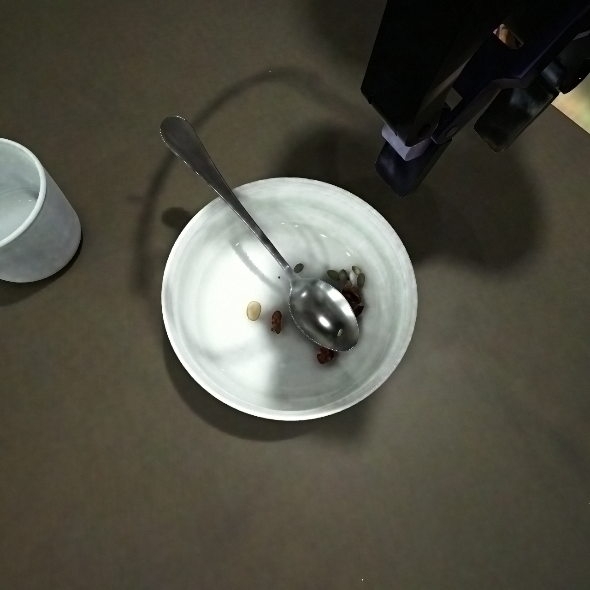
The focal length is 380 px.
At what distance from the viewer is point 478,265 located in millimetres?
328

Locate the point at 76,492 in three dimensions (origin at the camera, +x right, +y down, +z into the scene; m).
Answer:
(-0.151, 0.136, 0.259)

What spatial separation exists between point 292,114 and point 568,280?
0.29m

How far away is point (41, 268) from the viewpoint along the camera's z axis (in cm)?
28.1

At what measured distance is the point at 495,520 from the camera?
0.874 ft

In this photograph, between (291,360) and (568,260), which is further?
(568,260)

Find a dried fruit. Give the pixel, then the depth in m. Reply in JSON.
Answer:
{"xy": [346, 291], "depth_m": 0.288}

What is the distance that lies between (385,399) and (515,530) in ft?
0.40

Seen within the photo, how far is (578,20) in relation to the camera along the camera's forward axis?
0.353 ft

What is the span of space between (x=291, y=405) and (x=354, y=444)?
6.6 cm

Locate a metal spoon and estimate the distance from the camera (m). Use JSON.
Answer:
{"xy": [307, 308], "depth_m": 0.285}

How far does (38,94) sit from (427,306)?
41.3 cm

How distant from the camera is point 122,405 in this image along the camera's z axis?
0.28 metres

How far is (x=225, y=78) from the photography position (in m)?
0.38

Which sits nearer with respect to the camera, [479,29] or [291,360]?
[479,29]

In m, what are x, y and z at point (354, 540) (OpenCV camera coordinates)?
(0.041, 0.168, 0.258)

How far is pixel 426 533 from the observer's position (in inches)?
10.30

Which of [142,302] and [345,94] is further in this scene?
[345,94]

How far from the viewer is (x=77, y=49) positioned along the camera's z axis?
0.38m
